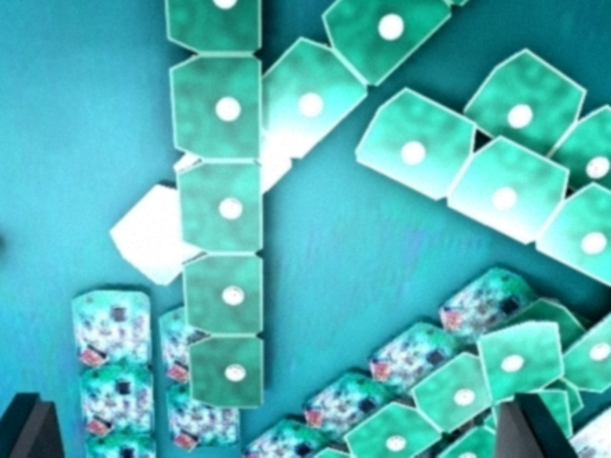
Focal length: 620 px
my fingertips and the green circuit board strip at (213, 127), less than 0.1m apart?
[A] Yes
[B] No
A
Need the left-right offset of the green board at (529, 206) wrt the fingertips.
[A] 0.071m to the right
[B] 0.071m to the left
A
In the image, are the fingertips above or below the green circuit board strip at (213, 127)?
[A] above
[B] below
B
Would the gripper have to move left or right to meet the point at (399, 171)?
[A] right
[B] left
A
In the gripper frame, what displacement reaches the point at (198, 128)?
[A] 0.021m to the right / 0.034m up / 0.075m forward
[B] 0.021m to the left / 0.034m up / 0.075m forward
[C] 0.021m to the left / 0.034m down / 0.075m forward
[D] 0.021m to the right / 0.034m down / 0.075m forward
B
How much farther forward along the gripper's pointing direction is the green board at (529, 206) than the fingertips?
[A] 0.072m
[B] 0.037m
A
